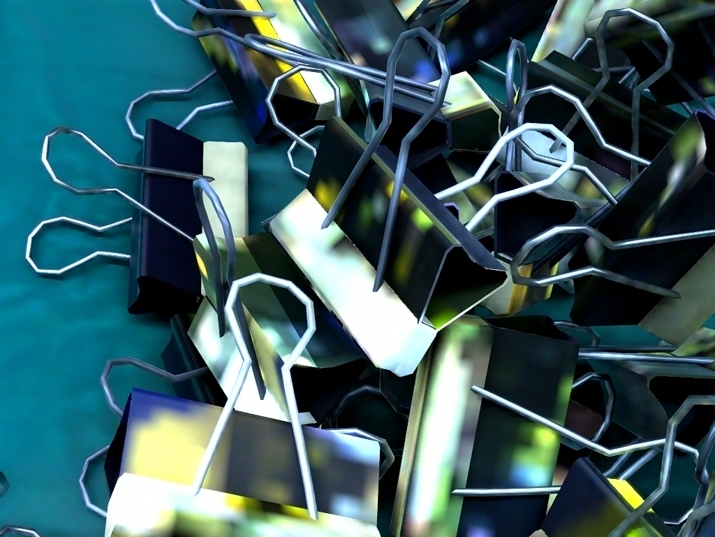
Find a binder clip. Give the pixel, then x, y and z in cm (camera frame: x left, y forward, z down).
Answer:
(491, 426), at (-2.3, 21.5, 2.7)

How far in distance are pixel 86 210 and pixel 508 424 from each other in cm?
12.5

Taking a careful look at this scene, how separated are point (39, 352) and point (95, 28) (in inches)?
3.69

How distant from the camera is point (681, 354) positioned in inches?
9.64

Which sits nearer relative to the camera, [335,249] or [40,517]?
[335,249]

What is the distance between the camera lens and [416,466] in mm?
214

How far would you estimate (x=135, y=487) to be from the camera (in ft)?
0.59

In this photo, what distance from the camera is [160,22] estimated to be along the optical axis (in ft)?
1.06

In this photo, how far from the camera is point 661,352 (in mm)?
249

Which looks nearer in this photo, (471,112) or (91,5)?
(471,112)

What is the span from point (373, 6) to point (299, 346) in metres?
0.11

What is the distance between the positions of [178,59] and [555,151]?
0.347 feet

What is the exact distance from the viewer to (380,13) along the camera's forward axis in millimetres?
290

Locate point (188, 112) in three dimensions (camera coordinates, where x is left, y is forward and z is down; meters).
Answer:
(0.041, 0.307, -0.038)

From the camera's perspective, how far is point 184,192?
0.909ft

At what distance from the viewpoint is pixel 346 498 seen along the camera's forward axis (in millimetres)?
196

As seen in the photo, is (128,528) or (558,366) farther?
(558,366)

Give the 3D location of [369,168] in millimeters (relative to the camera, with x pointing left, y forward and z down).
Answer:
(-2, 210, -17)
